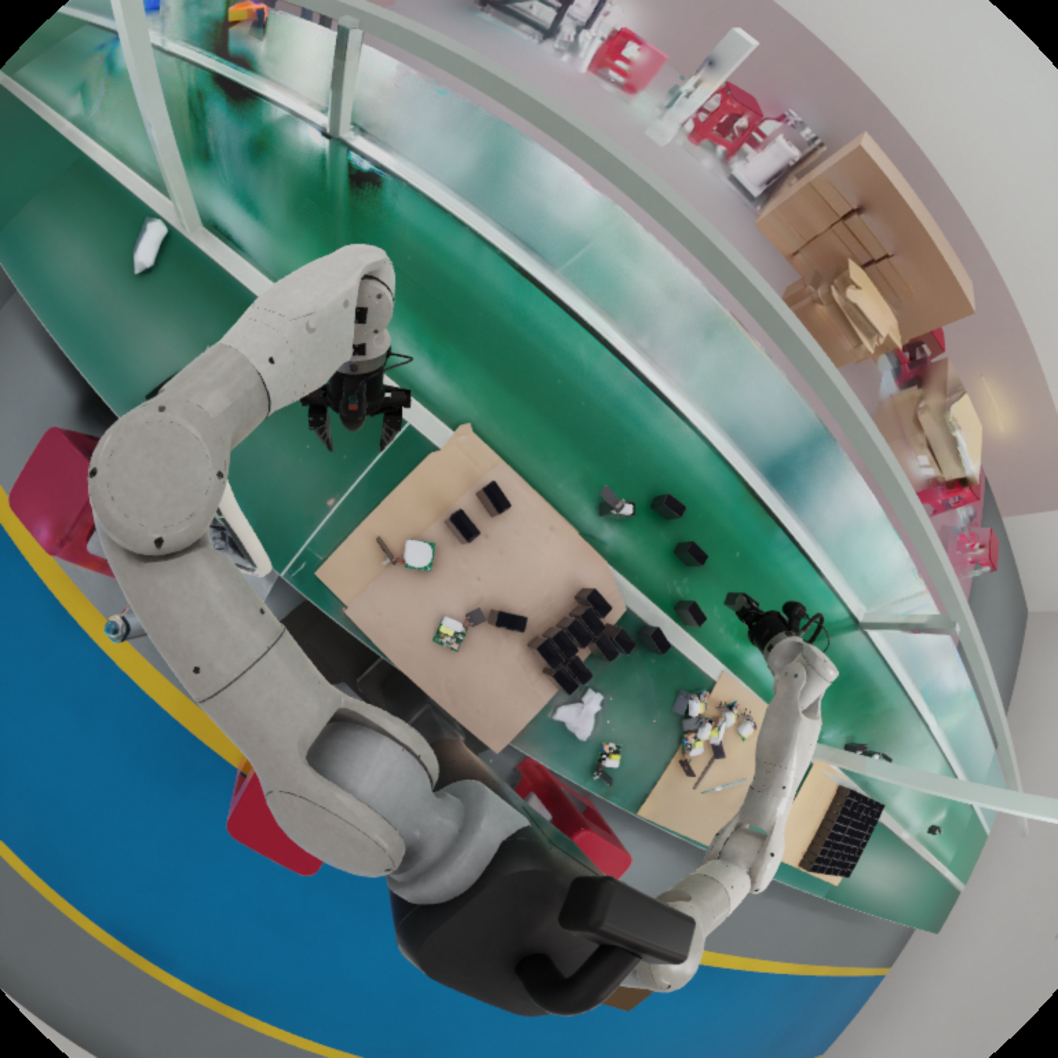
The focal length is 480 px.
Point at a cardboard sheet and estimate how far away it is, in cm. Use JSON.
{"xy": [405, 610], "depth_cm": 79.6}
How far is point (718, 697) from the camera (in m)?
0.999
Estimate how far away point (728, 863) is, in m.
0.552
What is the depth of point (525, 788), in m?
1.464
